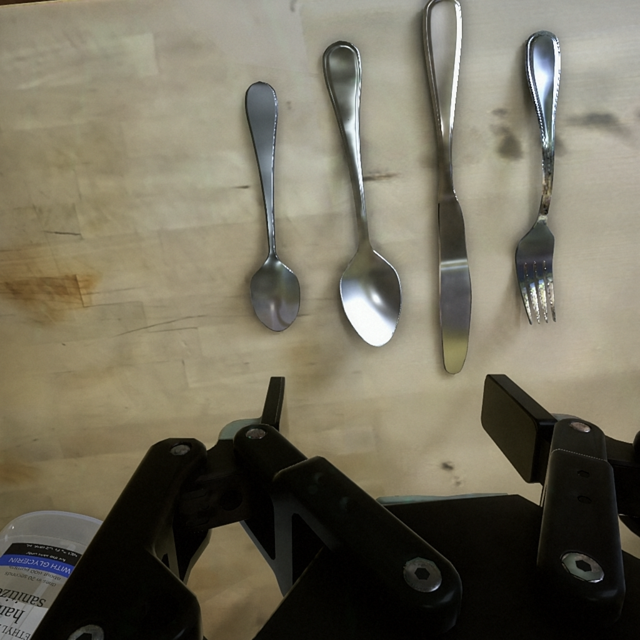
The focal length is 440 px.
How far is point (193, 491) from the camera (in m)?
0.104
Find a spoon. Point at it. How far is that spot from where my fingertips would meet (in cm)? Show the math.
Where the fingertips would meet: at (382, 387), depth ≈ 17.0 cm
Spoon: at (368, 272), depth ≈ 30.5 cm
Forward = object depth − fingertip depth = 30.5 − 17.0 = 13.5 cm
Right of the fingertips ≈ 0.9 cm
Down from the fingertips ≈ -5.9 cm
Total distance = √(forward² + right² + down²) = √(13.5² + 0.9² + (-5.9)²) = 14.8 cm
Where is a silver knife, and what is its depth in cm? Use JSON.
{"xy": [453, 320], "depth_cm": 31.8}
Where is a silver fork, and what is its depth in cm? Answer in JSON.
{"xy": [539, 67], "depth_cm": 27.2}
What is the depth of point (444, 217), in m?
0.297
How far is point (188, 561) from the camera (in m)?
0.102
